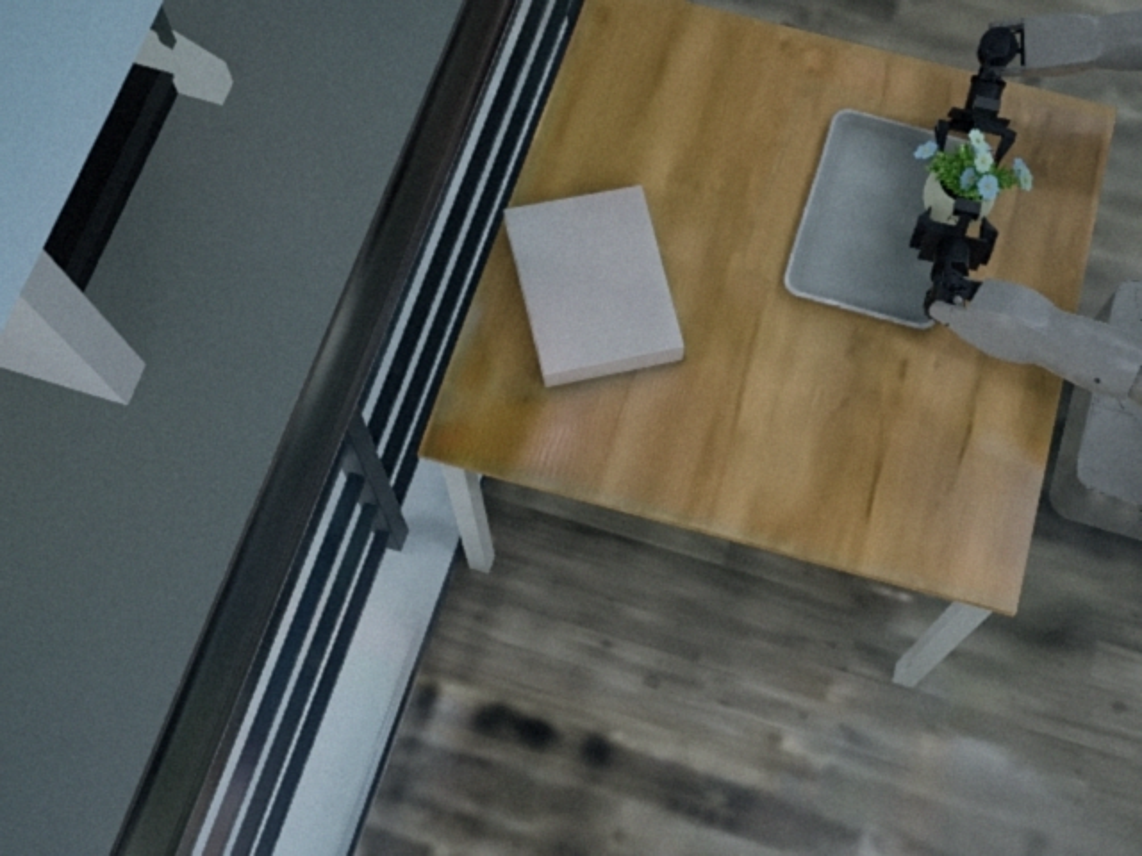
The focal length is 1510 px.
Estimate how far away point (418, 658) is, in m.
3.16
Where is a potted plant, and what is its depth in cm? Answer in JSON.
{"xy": [971, 170], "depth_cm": 252.0}
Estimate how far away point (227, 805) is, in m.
2.52
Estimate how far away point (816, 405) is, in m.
2.58
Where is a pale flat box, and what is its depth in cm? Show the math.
Pixel: (586, 296)
Edge pixels: (573, 198), (616, 372)
Size in the image = sqrt((616 - 573)**2 + (372 - 198)**2) = 179 px
True size ~ 32.6 cm
Distance from the camera = focal length * true size / size in the image = 1510 * 32.6 / 179 = 275.0 cm
